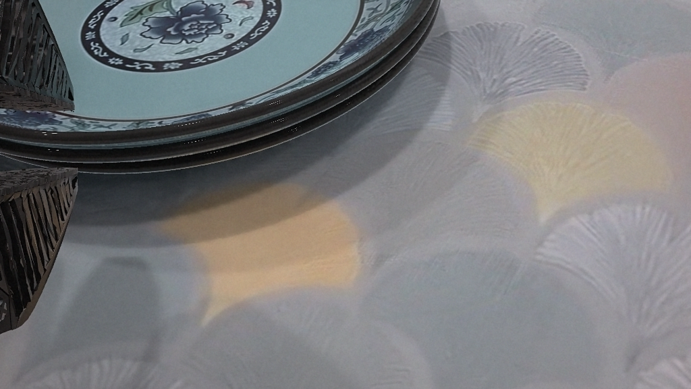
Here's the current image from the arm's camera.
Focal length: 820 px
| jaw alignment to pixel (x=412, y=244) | 8 cm to the right; 3 cm down |
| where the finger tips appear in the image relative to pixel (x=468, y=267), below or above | above |
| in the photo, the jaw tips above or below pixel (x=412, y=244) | above |
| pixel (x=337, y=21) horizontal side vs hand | right |
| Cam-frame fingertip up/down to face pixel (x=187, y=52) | up |
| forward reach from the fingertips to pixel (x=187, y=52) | 7 cm |
